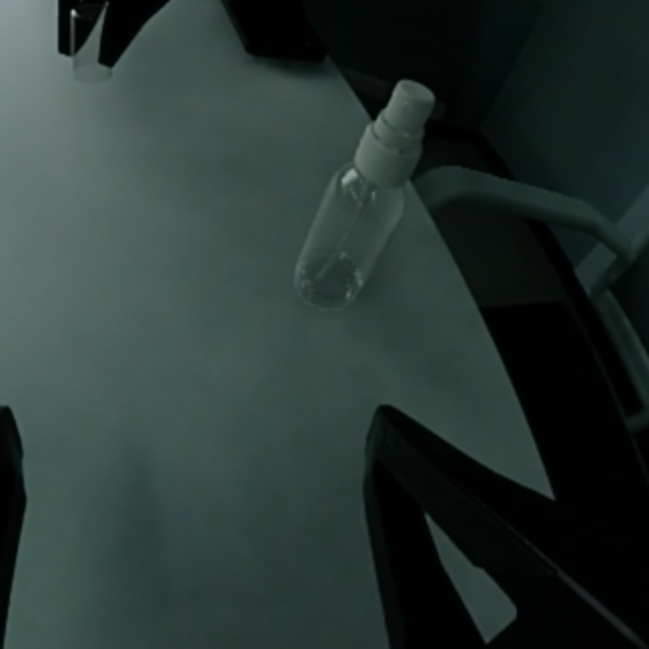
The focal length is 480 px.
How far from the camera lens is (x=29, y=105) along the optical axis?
9.65 inches

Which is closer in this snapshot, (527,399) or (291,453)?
(291,453)

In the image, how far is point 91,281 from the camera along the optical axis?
7.77 inches

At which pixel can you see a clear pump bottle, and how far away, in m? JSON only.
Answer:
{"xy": [353, 211], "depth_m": 0.176}

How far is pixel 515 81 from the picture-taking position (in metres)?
1.573

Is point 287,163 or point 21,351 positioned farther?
point 287,163

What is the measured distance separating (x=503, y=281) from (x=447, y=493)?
1476 millimetres

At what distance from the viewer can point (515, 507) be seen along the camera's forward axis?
64 mm

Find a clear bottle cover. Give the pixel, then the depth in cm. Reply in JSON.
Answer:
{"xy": [81, 51], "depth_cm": 20.0}

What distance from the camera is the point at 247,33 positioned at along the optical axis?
336 mm

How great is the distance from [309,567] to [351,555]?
17mm

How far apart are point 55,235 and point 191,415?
112 mm

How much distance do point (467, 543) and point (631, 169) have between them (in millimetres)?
1564

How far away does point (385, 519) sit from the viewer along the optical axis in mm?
94

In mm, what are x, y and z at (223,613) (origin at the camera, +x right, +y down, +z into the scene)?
(-30, 103, 148)

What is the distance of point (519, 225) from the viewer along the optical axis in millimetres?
1634

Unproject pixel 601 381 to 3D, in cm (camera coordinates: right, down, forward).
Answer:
(42.2, 9.1, 65.0)

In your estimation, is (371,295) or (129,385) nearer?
(129,385)

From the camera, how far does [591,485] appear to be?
54.8 cm
